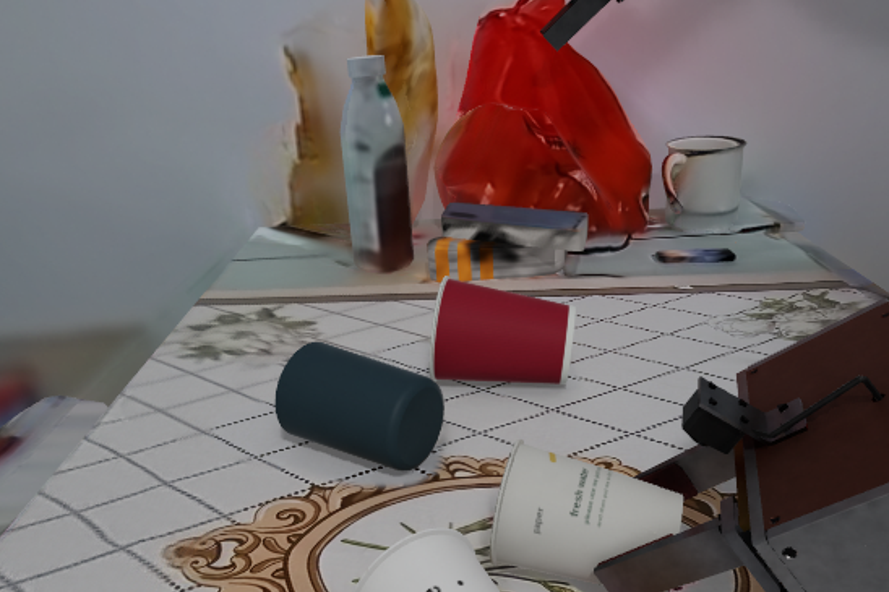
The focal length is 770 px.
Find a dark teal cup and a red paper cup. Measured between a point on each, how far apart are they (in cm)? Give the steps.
Dark teal cup: at (317, 391), depth ≈ 52.7 cm
Red paper cup: at (532, 346), depth ≈ 59.0 cm
Offset in the image plane ≈ 16.1 cm
Depth offset = 59.0 − 52.7 = 6.3 cm
Total distance = √(offset in the image plane² + depth offset²) = √(16.1² + 6.3²) = 17.3 cm
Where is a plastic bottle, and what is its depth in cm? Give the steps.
Location: (382, 133)
Opposite edges: (368, 76), (383, 272)
Size in pixels = √((383 − 368)² + (272 − 76)²) = 197 px
True size ≈ 22.2 cm
Depth = focal length × true size ÷ size in pixels = 770 × 22.2 ÷ 197 = 86.8 cm
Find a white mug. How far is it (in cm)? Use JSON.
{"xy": [696, 195], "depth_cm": 93.3}
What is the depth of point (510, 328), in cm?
59.3
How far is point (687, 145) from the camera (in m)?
0.987
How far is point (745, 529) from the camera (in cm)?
32.3
